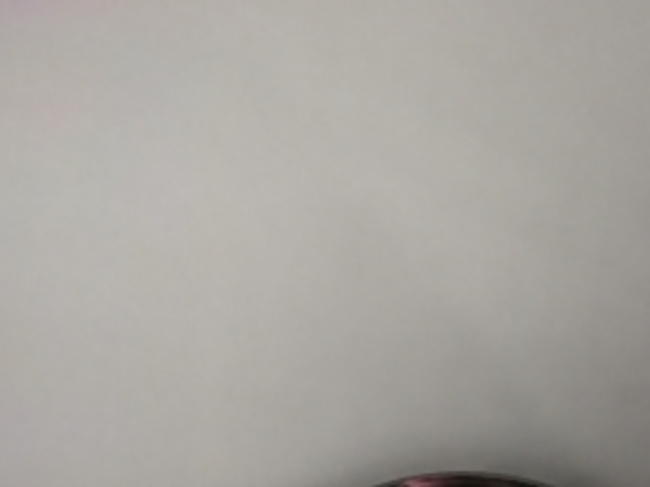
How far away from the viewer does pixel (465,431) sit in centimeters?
20.5 cm.

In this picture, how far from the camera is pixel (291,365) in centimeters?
20.7 cm.

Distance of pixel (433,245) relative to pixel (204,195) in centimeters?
3.6 cm.

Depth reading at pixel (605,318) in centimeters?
20.1 cm.

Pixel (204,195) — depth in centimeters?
20.7 cm.

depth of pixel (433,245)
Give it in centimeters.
20.3 cm.

